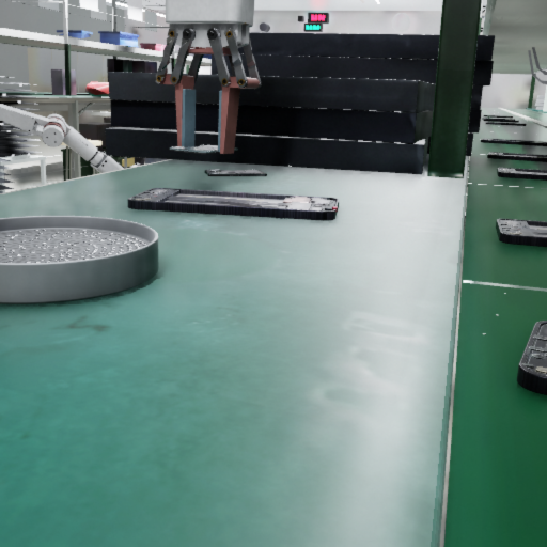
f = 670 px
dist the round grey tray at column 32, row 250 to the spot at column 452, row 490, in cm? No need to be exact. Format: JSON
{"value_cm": 25}
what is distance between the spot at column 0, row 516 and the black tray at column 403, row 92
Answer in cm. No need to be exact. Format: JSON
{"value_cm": 76}
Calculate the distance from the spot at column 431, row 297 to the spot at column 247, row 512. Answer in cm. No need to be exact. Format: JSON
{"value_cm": 20}
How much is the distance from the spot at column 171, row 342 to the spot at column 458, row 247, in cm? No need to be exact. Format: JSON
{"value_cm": 25}
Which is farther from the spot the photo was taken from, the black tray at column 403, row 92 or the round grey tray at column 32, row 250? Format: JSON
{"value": "black tray"}
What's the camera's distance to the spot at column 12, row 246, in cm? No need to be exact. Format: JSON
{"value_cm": 35}
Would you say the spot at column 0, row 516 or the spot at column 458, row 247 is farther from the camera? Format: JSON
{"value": "spot at column 458, row 247"}
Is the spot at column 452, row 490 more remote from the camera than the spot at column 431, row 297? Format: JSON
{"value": false}
